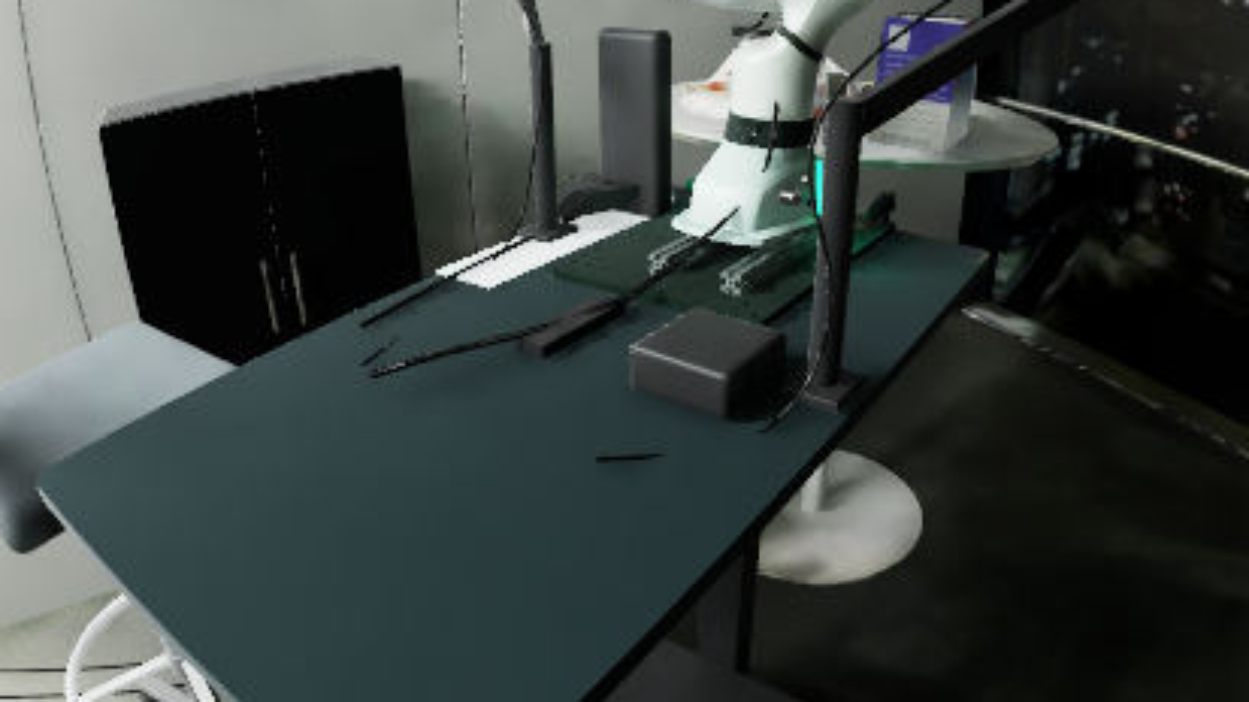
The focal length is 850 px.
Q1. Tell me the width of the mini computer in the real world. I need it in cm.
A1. 13.1 centimeters

